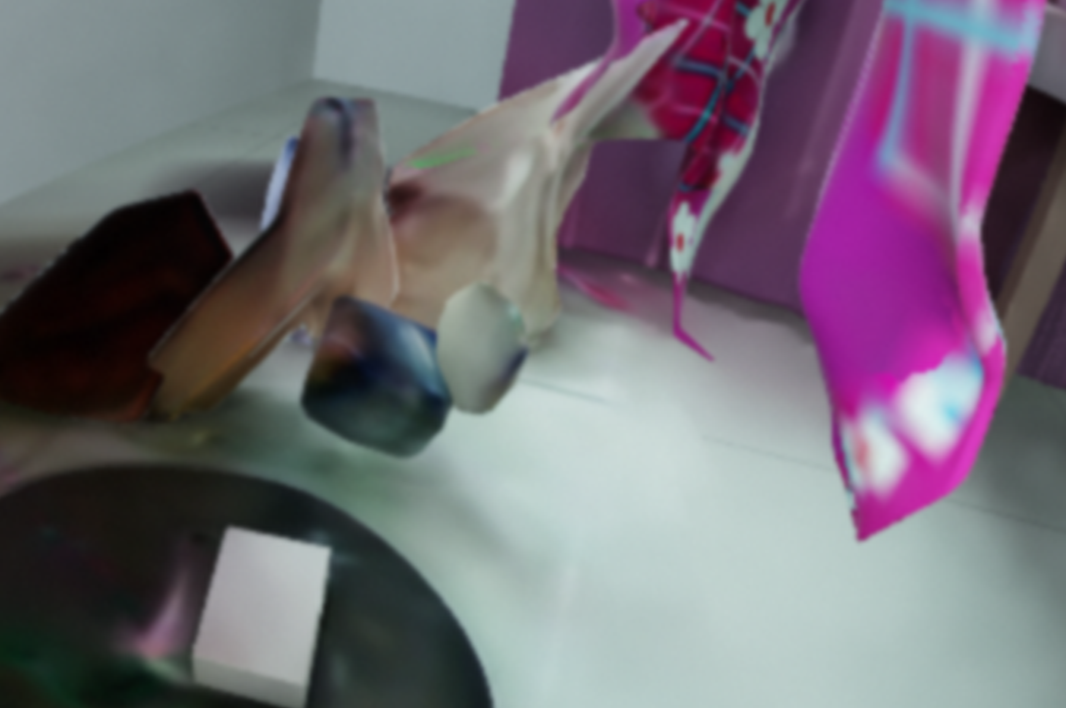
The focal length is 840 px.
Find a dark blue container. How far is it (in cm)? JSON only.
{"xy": [390, 361], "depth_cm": 53.6}
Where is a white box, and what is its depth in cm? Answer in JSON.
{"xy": [257, 614], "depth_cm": 44.0}
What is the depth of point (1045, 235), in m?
0.748
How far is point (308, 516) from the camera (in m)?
0.548
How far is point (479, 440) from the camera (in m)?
0.667
